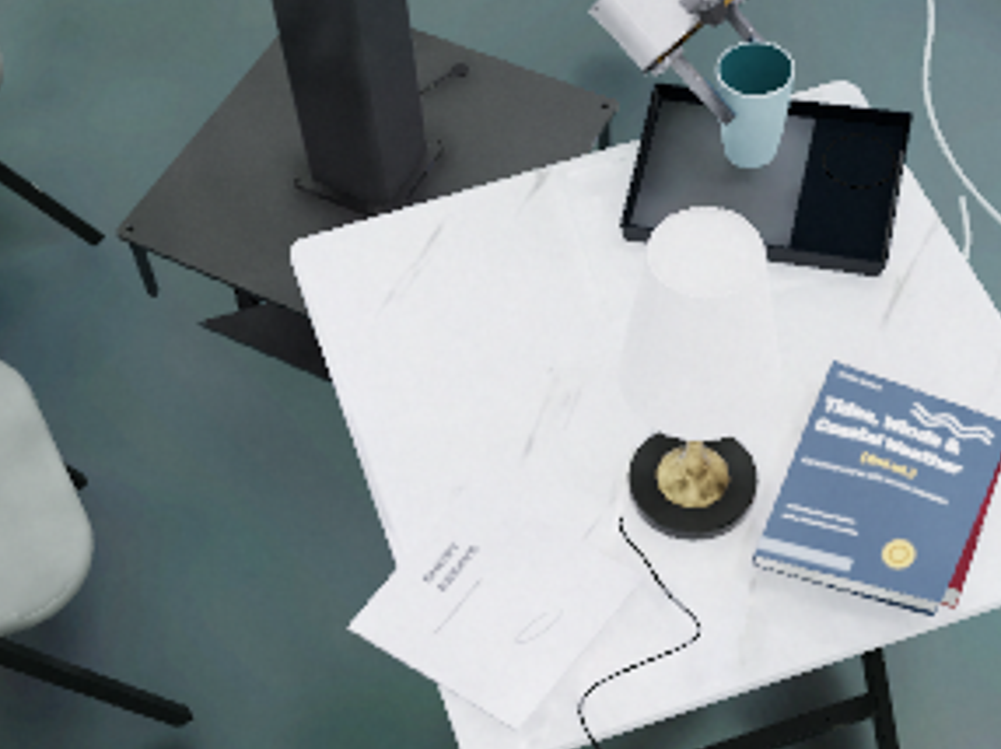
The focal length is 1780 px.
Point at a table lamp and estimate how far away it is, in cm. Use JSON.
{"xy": [708, 260], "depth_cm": 153.8}
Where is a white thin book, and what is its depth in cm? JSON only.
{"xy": [467, 631], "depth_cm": 178.2}
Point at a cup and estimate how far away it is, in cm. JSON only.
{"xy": [761, 78], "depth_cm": 199.2}
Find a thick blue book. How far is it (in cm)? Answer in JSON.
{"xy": [897, 509], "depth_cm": 173.0}
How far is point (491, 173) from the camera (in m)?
2.71
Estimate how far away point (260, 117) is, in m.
2.81
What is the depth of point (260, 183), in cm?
273.0
